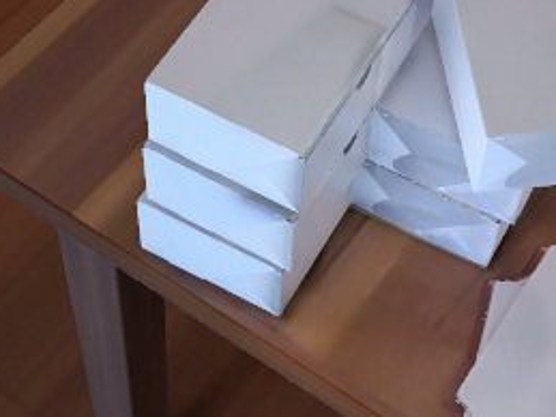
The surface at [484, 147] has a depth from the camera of 99.4 centimeters.
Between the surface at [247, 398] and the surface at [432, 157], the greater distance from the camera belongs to the surface at [247, 398].
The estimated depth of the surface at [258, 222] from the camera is 105.1 centimeters.
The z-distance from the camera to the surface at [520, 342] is 113.0 centimeters.
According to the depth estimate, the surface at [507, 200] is 108.8 centimeters from the camera.
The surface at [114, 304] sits 141.2 centimeters from the camera.
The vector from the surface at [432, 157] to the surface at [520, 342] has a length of 15.9 centimeters.
